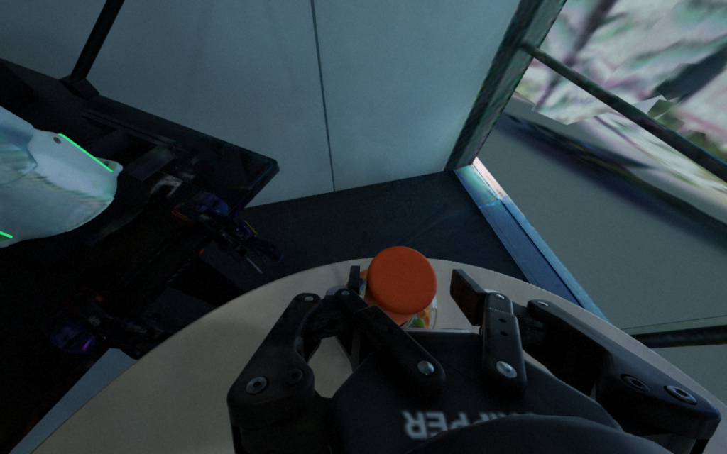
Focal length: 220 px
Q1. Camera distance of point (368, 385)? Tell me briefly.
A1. Roughly 2.7in from the viewpoint.

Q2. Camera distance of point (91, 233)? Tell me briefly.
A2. Roughly 14.2in from the viewpoint.

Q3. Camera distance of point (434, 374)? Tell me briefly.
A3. Roughly 2.6in from the viewpoint.

